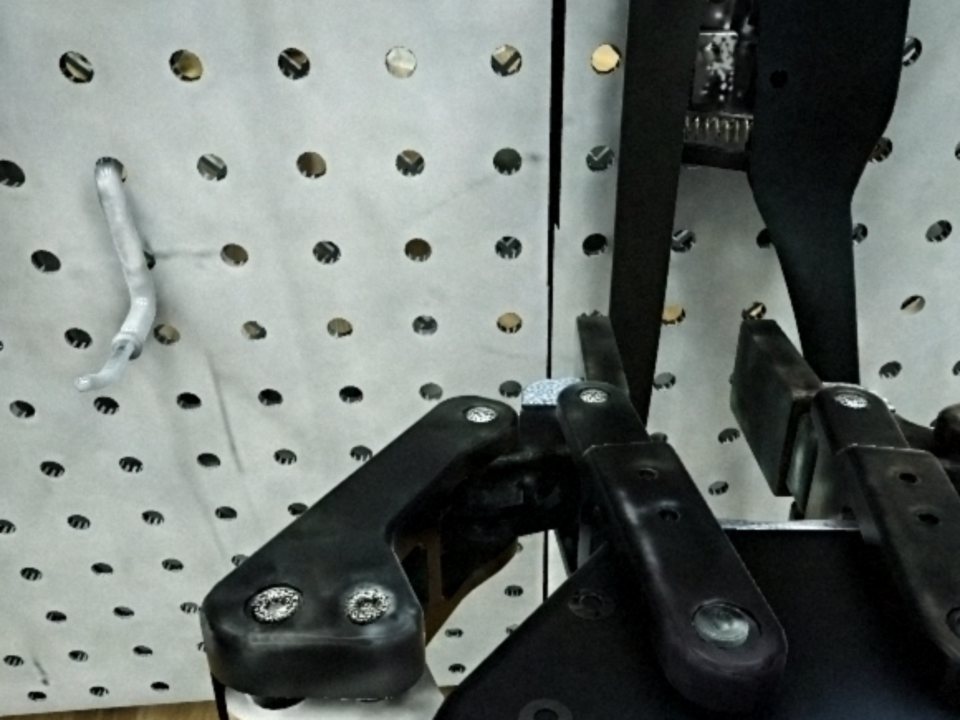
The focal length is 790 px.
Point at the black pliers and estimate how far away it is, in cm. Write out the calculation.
Pixel: (838, 30)
Endpoints: (619, 133), (873, 152)
Apparent span = √((873 - 619)² + (152 - 133)²) = 255 px
True span ≈ 5.6 cm
Distance from the camera = focal length × true span / apparent span = 790 × 5.6 / 255 = 17.3 cm
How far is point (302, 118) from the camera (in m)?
0.20
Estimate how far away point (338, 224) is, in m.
0.22
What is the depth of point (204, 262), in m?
0.22
